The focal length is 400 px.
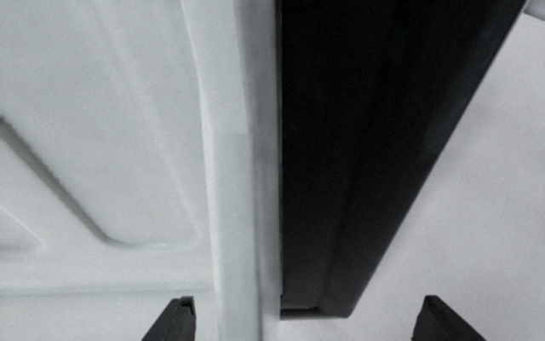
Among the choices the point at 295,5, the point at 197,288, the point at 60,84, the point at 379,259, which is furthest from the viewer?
the point at 197,288

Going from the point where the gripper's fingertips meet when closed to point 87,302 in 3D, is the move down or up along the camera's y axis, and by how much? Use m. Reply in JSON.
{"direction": "down", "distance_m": 0.027}

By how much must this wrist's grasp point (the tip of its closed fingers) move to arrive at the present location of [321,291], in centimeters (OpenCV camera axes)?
(1.6, 2.3, 9.7)

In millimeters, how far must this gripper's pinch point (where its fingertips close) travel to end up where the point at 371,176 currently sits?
40

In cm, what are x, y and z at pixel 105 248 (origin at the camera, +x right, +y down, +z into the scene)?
(-6.5, 3.0, 15.8)

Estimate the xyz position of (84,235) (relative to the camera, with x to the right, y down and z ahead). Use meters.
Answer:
(-0.069, 0.024, 0.147)

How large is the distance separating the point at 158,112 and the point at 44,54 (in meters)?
0.025

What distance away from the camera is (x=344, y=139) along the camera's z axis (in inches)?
3.73

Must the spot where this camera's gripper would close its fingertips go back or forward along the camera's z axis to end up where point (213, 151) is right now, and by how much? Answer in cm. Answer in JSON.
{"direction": "back", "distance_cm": 3.4}

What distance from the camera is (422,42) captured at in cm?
7.0

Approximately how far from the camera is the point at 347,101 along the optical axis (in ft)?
0.275

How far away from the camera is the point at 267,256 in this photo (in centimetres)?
7.6

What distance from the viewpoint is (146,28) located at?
0.242 feet

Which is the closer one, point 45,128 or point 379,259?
point 45,128

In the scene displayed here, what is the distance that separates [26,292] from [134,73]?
166 millimetres

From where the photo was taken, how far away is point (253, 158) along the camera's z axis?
0.221 feet

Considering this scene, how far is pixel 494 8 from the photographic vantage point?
6.4 centimetres

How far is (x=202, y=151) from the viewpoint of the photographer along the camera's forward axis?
10.6 centimetres

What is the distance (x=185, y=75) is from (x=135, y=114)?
0.88 inches

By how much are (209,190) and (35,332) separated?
0.167m

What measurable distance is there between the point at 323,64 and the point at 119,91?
0.155 ft

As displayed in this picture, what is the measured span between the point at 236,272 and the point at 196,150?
46 mm

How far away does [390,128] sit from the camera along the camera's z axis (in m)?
0.089

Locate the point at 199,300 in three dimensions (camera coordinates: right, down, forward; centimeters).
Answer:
(-3.5, 6.2, 19.3)

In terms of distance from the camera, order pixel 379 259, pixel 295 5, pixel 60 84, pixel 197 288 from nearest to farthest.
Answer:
pixel 295 5 < pixel 60 84 < pixel 379 259 < pixel 197 288

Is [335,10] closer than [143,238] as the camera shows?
Yes

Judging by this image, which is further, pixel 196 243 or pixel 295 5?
pixel 196 243
